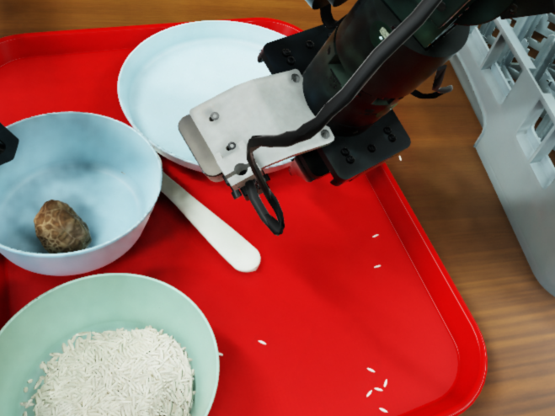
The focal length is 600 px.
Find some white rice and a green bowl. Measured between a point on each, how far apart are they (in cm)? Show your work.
White rice: pixel (120, 370), depth: about 35.1 cm
Green bowl: pixel (13, 367), depth: about 33.1 cm
Offset in the image plane: about 5.2 cm
Depth offset = 35.1 - 33.1 = 2.0 cm
Total distance = sqrt(offset in the image plane^2 + depth offset^2) = sqrt(5.2^2 + 2.0^2) = 5.6 cm
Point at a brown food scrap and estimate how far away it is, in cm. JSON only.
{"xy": [64, 226], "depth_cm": 39.2}
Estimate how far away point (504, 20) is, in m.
0.549
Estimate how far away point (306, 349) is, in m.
0.403
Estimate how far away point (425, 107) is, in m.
0.603
